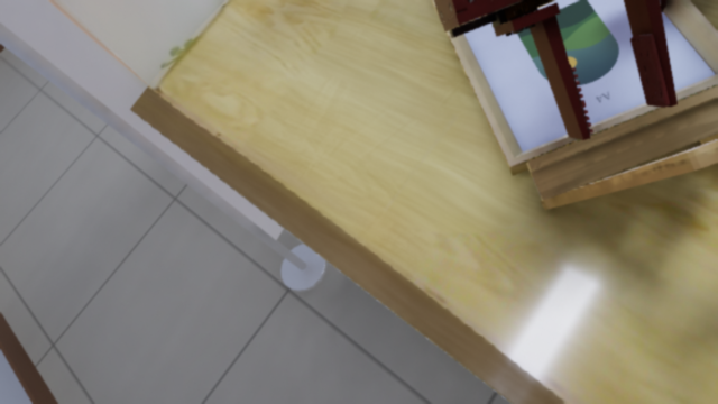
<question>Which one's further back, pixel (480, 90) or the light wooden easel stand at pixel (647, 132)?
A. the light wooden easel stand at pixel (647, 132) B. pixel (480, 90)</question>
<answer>B</answer>
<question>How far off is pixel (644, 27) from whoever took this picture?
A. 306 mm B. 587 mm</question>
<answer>A</answer>
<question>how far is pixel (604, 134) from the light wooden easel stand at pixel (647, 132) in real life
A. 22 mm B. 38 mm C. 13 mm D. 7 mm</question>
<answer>B</answer>
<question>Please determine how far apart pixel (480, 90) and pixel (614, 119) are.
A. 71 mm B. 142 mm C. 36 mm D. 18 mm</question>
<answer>B</answer>
